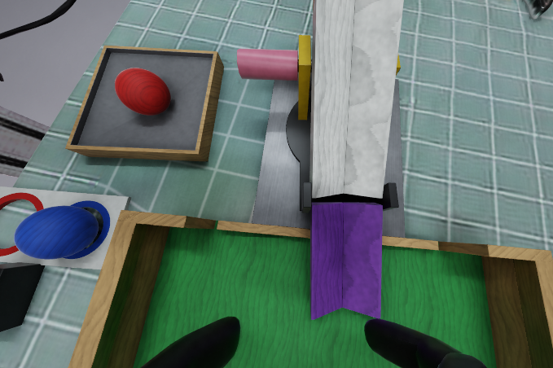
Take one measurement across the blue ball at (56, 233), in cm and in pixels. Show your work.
True size: about 4.0 cm
Edge pixels: (51, 206), (61, 258)
Apparent size = sqrt((61 - 51)^2 + (258 - 206)^2) = 53 px
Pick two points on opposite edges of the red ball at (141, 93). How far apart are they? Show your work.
True size: about 4.0 cm
Edge pixels: (133, 110), (152, 72)
Apparent size = sqrt((152 - 133)^2 + (110 - 72)^2) = 42 px
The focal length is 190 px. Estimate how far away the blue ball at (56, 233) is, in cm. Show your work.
Depth = focal length * true size / apparent size = 190 * 4.0 / 53 = 14.3 cm
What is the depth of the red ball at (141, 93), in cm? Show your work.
Depth = focal length * true size / apparent size = 190 * 4.0 / 42 = 18.1 cm
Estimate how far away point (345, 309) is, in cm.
16.4
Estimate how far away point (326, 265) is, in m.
0.15
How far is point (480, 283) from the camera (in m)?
0.17
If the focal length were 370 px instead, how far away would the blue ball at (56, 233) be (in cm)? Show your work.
Depth = focal length * true size / apparent size = 370 * 4.0 / 53 = 27.9 cm
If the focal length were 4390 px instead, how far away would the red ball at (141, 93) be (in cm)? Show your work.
Depth = focal length * true size / apparent size = 4390 * 4.0 / 42 = 418.1 cm
